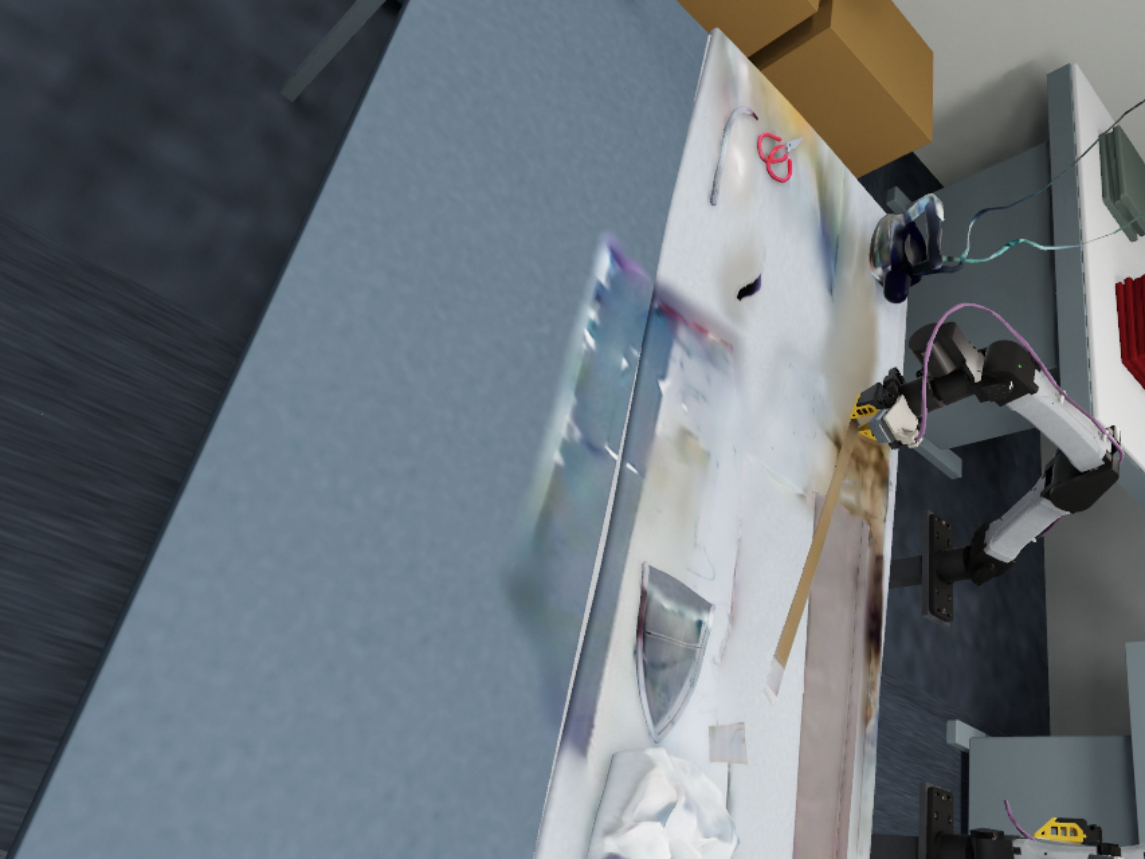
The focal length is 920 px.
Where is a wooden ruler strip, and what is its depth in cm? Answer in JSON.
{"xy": [772, 681], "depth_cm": 100.9}
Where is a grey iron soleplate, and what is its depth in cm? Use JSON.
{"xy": [671, 603], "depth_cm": 124.4}
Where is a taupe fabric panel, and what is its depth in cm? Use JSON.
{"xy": [826, 839], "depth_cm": 135.8}
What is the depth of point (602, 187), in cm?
135.2
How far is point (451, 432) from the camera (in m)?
1.065
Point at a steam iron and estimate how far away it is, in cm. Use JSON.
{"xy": [900, 236], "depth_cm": 185.7}
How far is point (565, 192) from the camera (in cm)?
129.4
